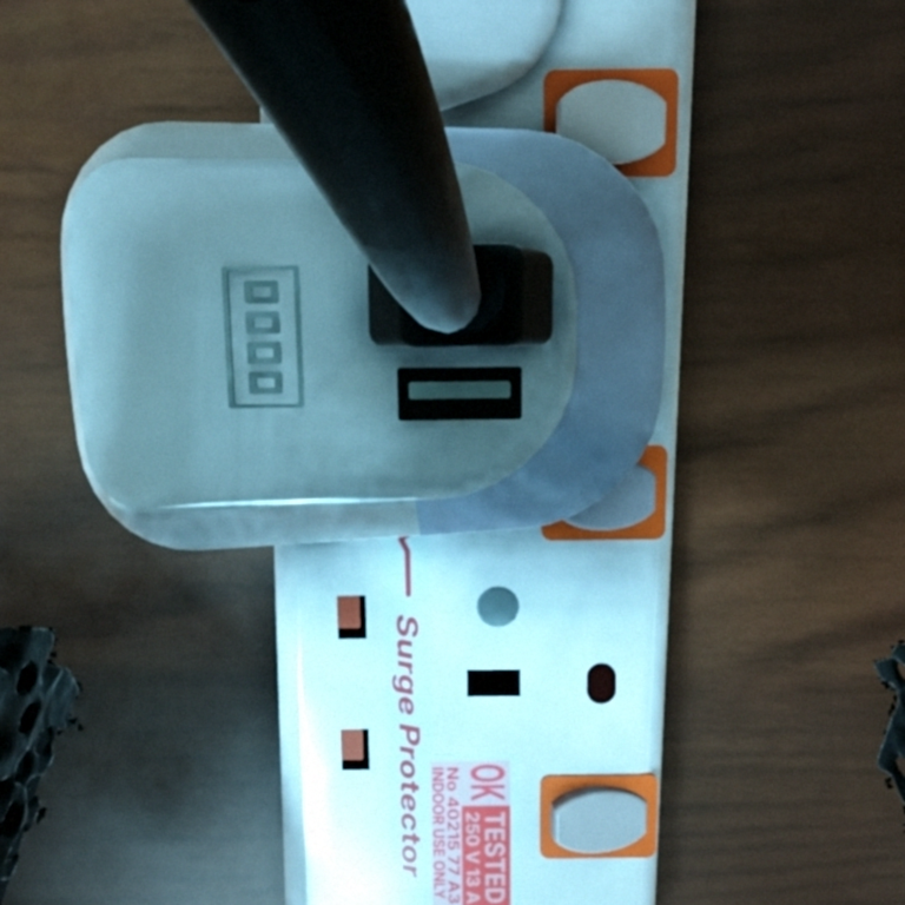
[request] The gripper must shift which way to line up with point (x=30, y=467), left or right?
[reply] left
[request] Range to point (x=553, y=228) (inches)?
[reply] The depth is 3.2 in.
[request] depth of point (x=30, y=467)
(in inches)
[reply] Around 5.7 in.
[request] Point (x=553, y=228) - up or down from the gripper axis in the wrist image?
[reply] The gripper should go up.
[request] Across and up/down, how far is point (x=475, y=420) from where the TCP is pointing (inches)?
[reply] The move is 0.0 in to the left and 1.0 in up.
[request] If I wanted my jaws lined up with point (x=553, y=228), how far would I slide sideways (inches)?
[reply] It's 0.3 in to the right.
